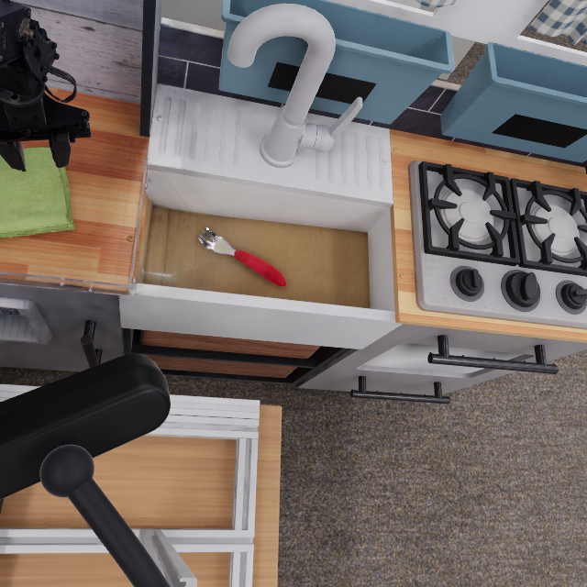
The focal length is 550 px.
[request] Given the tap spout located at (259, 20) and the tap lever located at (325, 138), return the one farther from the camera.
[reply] The tap lever
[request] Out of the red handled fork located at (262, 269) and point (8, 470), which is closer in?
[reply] Point (8, 470)
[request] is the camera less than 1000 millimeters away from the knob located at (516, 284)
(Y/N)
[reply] Y
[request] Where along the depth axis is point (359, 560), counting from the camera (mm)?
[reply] 1077 millimeters
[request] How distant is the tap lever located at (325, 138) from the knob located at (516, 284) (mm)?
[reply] 311 millimeters
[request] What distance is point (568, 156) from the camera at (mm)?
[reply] 765 millimeters
